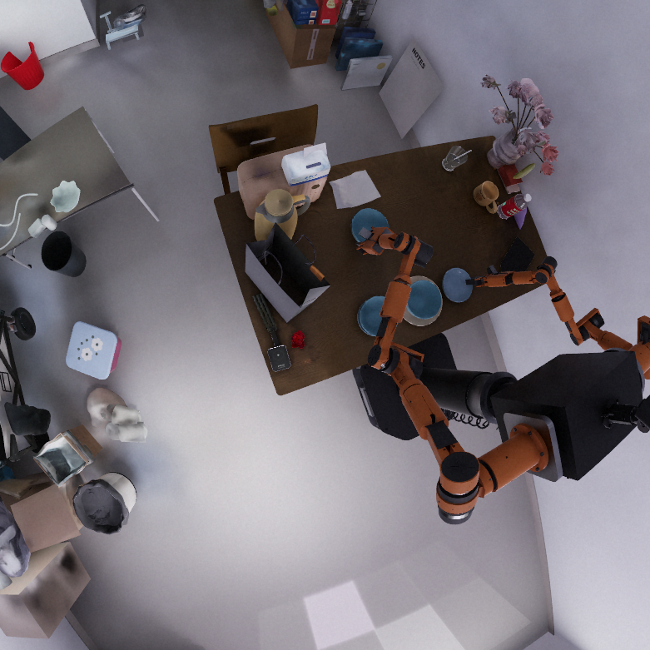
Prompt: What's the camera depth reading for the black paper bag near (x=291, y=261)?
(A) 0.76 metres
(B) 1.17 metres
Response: (B) 1.17 metres

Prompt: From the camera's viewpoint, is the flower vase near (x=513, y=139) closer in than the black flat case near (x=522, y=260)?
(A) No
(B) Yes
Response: (B) Yes

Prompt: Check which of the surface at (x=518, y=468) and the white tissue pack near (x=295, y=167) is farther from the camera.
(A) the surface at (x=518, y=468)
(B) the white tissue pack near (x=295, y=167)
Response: (B) the white tissue pack near (x=295, y=167)

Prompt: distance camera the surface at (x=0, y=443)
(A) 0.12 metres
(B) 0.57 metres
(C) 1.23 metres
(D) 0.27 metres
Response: (C) 1.23 metres

